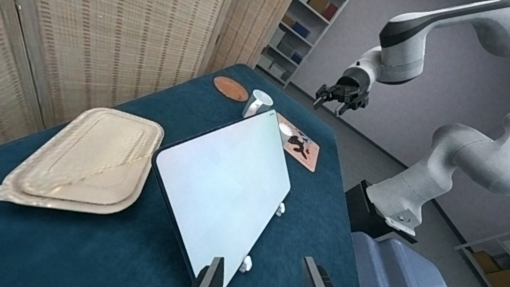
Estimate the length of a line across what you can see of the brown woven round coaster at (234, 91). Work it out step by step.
True size ≈ 15.2 cm
Opposite edges: (215, 78), (246, 99)
Size in pixels = √((246 - 215)² + (99 - 78)²) = 37 px
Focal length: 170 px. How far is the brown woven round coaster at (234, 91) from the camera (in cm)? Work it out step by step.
Distance from the camera = focal length × true size / size in pixels = 170 × 15.2 / 37 = 69.8 cm
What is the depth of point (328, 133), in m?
0.968
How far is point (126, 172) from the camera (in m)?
0.257
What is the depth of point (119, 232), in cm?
24.5
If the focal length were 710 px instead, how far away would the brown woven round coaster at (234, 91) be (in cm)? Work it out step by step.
Distance from the camera = focal length × true size / size in pixels = 710 × 15.2 / 37 = 291.7 cm
